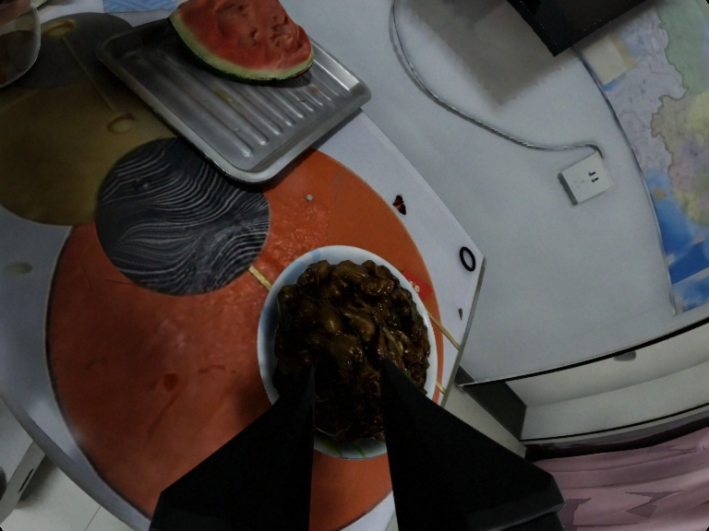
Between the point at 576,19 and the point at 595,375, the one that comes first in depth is the point at 576,19.
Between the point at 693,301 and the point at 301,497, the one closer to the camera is the point at 301,497.
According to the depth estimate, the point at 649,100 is 0.317 m from the camera.
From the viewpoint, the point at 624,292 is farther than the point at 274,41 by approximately 0.280 m.
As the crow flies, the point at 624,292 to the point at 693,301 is 0.267 m.
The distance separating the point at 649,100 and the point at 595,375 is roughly 1.332 m.
